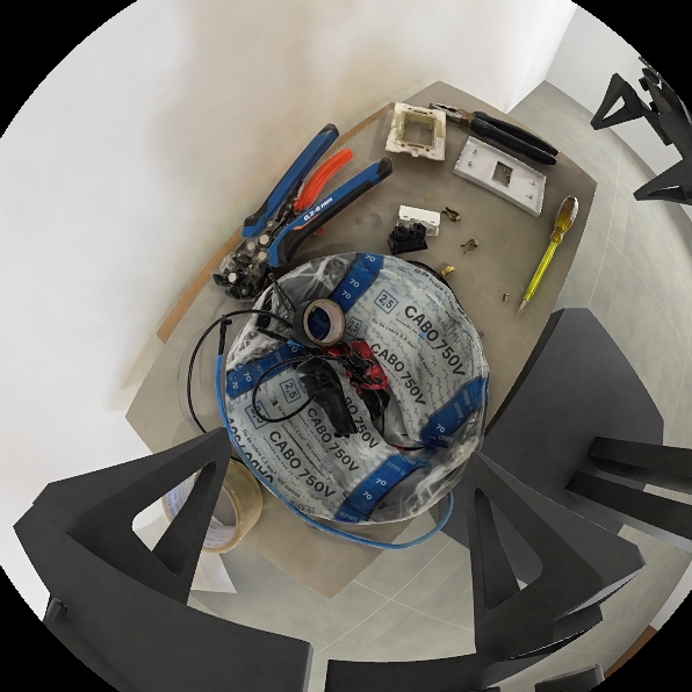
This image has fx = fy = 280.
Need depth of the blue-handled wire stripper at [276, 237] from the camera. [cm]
26.1 cm
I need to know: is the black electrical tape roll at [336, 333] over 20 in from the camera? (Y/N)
N
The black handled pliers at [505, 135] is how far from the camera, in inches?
11.0 in
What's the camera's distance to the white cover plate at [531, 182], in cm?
28.6 cm
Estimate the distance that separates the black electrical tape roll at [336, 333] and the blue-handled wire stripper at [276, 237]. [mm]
116 mm
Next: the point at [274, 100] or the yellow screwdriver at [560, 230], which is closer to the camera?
The point at [274, 100]
